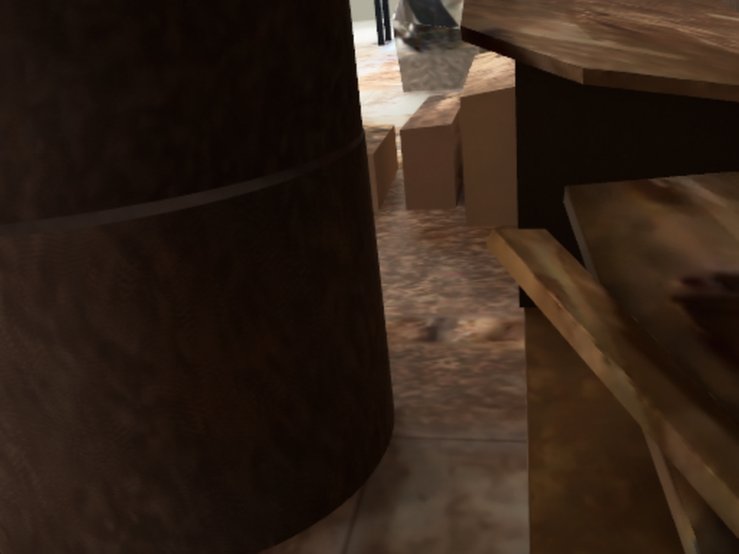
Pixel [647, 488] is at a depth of 44.8 centimetres.
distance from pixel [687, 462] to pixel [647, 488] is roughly 14.3 centimetres
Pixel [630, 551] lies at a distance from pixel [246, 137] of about 35.8 centimetres.
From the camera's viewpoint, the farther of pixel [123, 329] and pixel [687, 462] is pixel [123, 329].
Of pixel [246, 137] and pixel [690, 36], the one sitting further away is pixel [690, 36].
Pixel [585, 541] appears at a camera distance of 41.4 centimetres.
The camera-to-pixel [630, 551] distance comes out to 40.3 centimetres.
